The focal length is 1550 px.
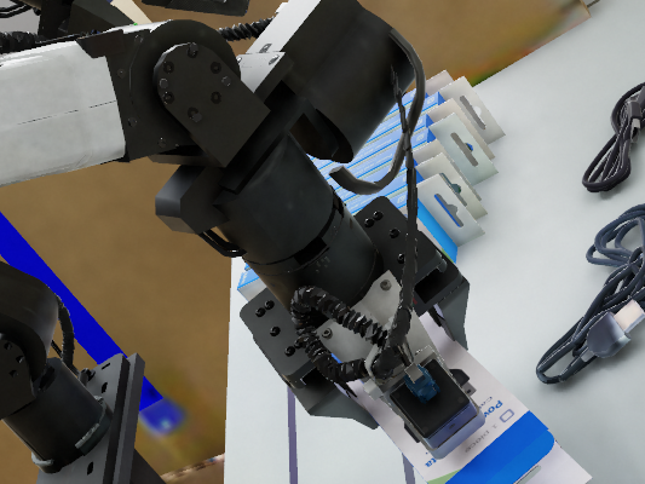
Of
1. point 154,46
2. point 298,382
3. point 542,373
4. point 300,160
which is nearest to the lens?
point 154,46

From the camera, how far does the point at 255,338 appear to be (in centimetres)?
81.6

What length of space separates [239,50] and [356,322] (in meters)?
0.623

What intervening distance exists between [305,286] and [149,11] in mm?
593

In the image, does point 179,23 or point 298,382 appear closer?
point 179,23

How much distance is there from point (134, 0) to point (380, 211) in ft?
1.740

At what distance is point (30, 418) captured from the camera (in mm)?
1140

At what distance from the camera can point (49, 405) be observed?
3.741 feet

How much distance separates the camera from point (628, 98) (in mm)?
1107

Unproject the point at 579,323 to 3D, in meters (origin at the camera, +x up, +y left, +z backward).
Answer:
(-0.049, -0.152, -0.922)

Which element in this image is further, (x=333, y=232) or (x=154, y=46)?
(x=333, y=232)

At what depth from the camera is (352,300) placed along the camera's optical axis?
78.5cm

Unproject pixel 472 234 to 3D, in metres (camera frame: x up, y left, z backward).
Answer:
(0.006, -0.107, -1.106)

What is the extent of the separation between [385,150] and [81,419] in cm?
30.3

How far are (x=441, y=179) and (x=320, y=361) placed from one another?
340 millimetres

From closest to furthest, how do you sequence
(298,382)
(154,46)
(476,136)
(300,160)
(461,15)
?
(154,46)
(300,160)
(298,382)
(476,136)
(461,15)

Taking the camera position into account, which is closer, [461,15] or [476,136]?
[476,136]

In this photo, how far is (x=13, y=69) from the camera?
66.7 centimetres

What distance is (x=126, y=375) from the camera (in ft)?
4.079

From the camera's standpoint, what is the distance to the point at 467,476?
76.1cm

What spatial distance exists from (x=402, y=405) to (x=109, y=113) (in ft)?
0.646

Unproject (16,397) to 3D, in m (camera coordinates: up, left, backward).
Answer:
(-0.112, 0.221, -1.120)

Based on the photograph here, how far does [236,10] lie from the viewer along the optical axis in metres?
1.018
